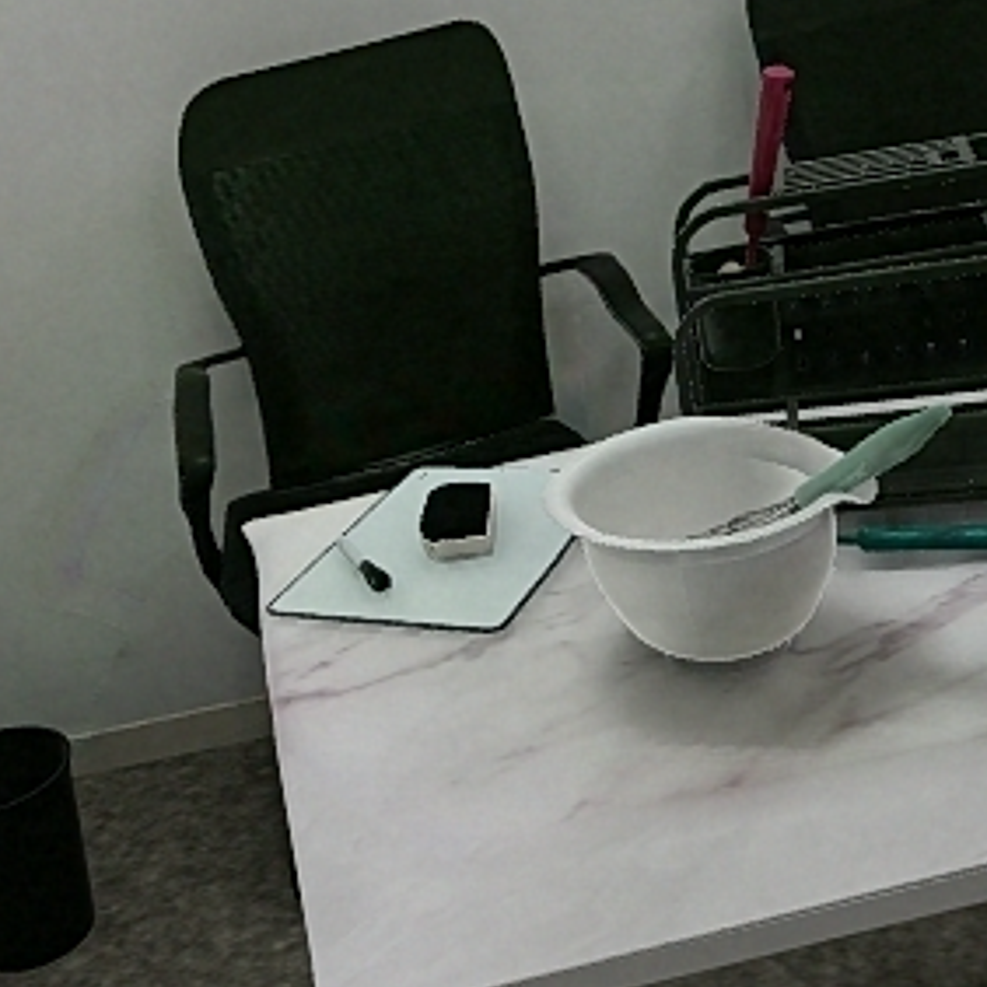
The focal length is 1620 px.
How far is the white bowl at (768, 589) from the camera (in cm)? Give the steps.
Actual span ~ 20.6 cm
Edges: (571, 459), (822, 592)
Span in pixels = sqrt((822 - 571)**2 + (592 - 459)**2) = 284 px
Depth = focal length * actual span / span in pixels = 1620 * 20.6 / 284 = 117.5 cm
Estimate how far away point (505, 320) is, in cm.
223.6
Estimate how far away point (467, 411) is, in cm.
229.4
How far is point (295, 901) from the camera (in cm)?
216.1
